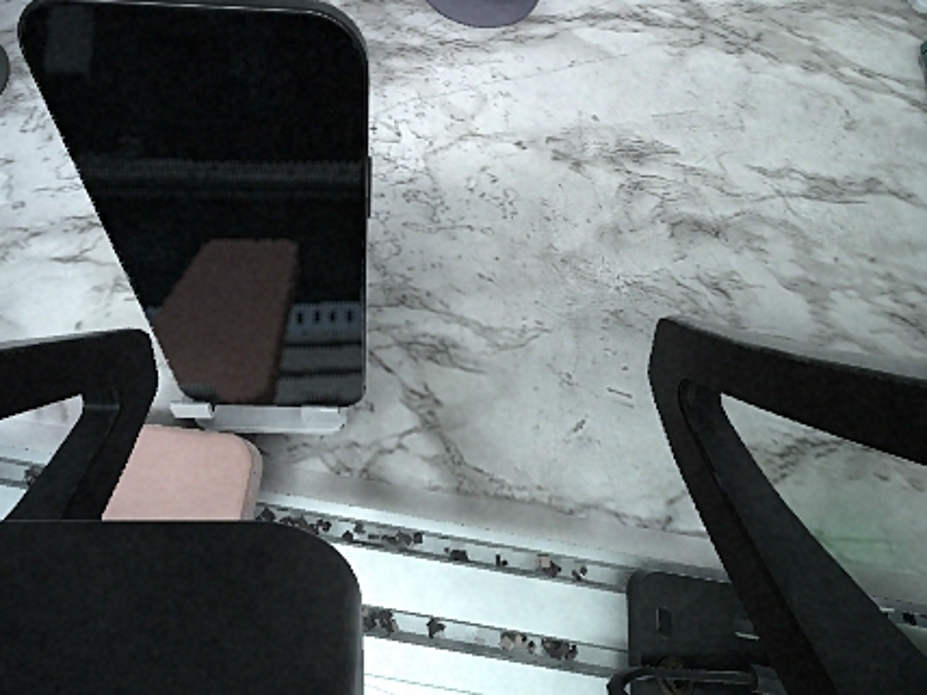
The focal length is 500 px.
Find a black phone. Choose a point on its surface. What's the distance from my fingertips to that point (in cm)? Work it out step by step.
Where the fingertips would meet: pixel (399, 357), depth ≈ 10.0 cm
Black phone: pixel (232, 180), depth ≈ 12.3 cm
Forward = object depth − fingertip depth = 12.3 − 10.0 = 2.3 cm
Right of the fingertips ≈ -4.1 cm
Down from the fingertips ≈ -4.0 cm
Distance = √(forward² + right² + down²) = √(2.3² + (-4.1)² + (-4.0)²) = 6.2 cm
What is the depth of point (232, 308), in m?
0.157
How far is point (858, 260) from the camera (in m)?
0.280
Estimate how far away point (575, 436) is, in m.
0.231
